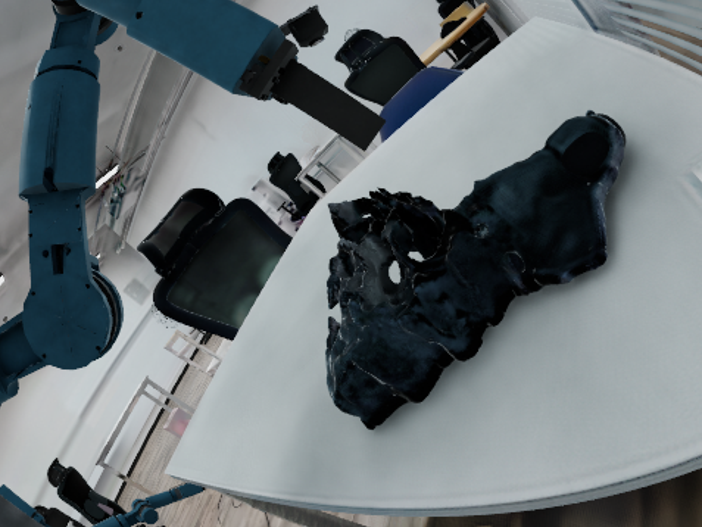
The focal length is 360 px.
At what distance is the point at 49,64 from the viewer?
184mm

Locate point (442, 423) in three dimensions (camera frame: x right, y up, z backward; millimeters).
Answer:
(57, -101, -209)

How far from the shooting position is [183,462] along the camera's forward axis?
1.876 feet

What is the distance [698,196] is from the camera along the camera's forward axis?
0.456 feet

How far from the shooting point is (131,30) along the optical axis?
15.2 centimetres

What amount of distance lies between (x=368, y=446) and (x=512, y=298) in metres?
0.150

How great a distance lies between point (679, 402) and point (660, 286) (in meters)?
0.065

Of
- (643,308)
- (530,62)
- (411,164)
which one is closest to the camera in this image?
(643,308)

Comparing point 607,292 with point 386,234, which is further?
point 386,234

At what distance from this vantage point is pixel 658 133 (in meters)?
0.190

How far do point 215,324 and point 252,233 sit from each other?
0.376 metres

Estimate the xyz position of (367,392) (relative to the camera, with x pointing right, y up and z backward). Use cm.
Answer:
(1.1, -9.1, -24.6)

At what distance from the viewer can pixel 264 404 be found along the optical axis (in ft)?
1.507

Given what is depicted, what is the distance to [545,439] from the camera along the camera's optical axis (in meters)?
0.146

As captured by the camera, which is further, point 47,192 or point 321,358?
point 321,358

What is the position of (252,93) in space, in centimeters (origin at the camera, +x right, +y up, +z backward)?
(-5.5, 9.3, -17.9)

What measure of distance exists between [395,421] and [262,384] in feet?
1.055

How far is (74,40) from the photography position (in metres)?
0.208

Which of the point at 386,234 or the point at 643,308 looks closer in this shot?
the point at 643,308

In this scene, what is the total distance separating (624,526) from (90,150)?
1.048 metres

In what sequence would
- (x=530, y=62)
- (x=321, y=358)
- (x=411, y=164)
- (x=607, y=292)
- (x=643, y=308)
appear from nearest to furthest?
(x=643, y=308) → (x=607, y=292) → (x=321, y=358) → (x=530, y=62) → (x=411, y=164)

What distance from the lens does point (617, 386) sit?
0.131 meters

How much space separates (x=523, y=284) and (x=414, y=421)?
4.62 inches
